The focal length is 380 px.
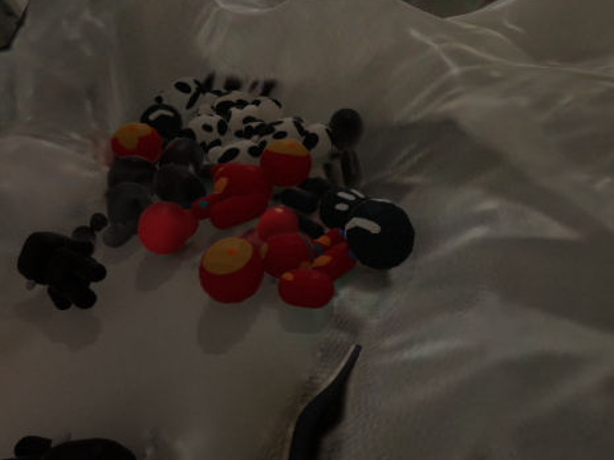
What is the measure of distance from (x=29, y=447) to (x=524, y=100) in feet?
0.551

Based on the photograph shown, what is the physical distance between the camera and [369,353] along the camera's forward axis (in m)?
0.103

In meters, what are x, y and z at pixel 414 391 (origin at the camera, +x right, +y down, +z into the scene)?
(0.023, 0.035, 0.081)

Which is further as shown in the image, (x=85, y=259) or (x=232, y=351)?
(x=85, y=259)

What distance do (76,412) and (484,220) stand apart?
5.14 inches

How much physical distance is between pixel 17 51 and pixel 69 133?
0.067 m

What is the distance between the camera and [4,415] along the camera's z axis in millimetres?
124

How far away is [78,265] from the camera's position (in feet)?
0.465

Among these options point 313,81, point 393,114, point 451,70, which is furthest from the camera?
point 313,81

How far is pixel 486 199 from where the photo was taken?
0.343 ft

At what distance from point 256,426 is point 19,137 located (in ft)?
0.593

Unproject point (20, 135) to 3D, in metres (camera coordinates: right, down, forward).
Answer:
(-0.137, -0.045, 0.190)

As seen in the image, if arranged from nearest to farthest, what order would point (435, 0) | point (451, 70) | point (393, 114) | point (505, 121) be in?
point (505, 121) < point (451, 70) < point (393, 114) < point (435, 0)

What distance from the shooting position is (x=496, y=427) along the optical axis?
7.2cm

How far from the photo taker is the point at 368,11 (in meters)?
0.169

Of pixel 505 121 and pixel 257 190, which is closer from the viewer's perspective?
pixel 505 121

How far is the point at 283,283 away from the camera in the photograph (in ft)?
0.390

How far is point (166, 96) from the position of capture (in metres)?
0.274

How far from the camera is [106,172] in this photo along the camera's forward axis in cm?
19.6

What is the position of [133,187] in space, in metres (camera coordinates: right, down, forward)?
(-0.080, -0.020, 0.179)

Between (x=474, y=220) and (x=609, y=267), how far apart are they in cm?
3.2

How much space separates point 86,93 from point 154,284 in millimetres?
144

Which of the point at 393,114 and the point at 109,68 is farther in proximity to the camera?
the point at 109,68
